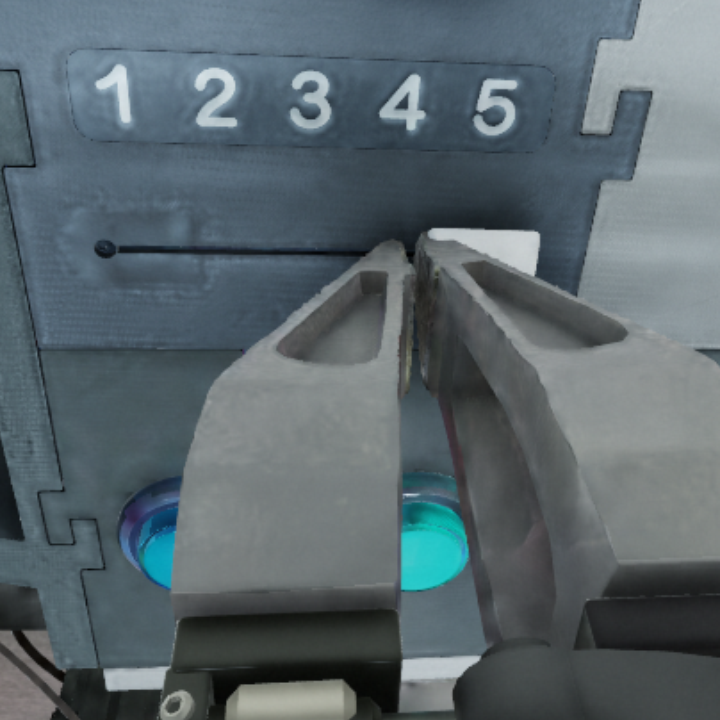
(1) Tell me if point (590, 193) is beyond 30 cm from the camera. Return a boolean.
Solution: False
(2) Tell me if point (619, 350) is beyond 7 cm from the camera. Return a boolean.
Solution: True
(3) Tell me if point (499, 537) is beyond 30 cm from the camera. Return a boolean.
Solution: False
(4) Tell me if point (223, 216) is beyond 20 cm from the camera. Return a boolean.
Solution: False
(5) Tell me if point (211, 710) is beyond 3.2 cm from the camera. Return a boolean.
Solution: True
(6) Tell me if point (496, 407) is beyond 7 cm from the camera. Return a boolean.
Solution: True
